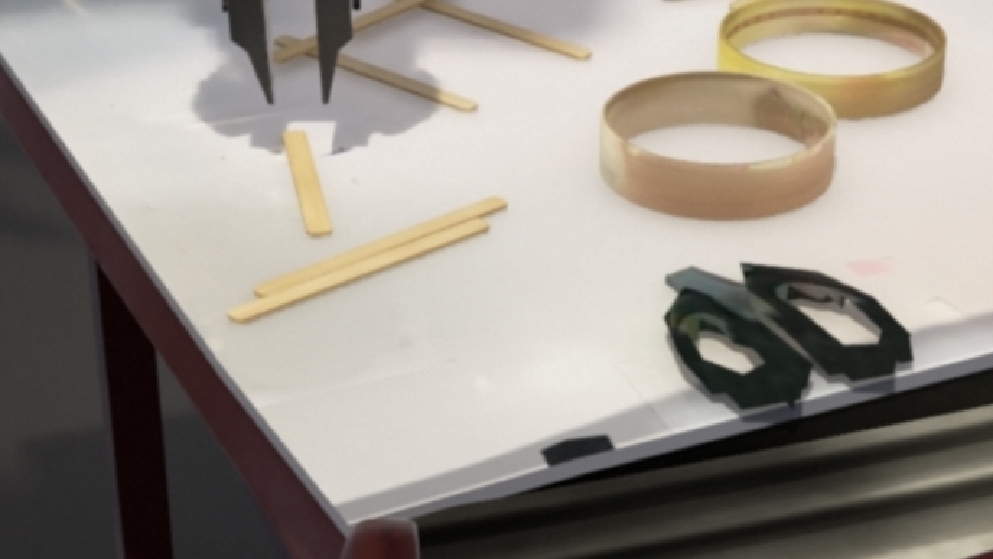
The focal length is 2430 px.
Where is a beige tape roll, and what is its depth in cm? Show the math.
Pixel: (720, 103)
Endpoints: (600, 142), (835, 149)
Size in pixels = sqrt((835 - 600)^2 + (149 - 142)^2) = 235 px
Actual size ≈ 8.9 cm
Distance = focal length * actual size / size in pixels = 2430 * 8.9 / 235 = 92.0 cm
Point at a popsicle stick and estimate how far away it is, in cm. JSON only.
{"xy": [347, 259], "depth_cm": 86.9}
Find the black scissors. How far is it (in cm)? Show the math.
Pixel: (771, 291)
Endpoints: (671, 335), (910, 335)
Size in pixels = 910 - 671 = 239 px
Actual size ≈ 8.0 cm
Distance = focal length * actual size / size in pixels = 2430 * 8.0 / 239 = 81.3 cm
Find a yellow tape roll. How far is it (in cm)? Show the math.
Pixel: (816, 12)
Endpoints: (717, 44), (943, 65)
Size in pixels = sqrt((943 - 717)^2 + (65 - 44)^2) = 227 px
Actual size ≈ 9.3 cm
Distance = focal length * actual size / size in pixels = 2430 * 9.3 / 227 = 99.6 cm
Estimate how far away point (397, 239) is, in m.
0.883
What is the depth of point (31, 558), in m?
1.939
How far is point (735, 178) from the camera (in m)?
0.894
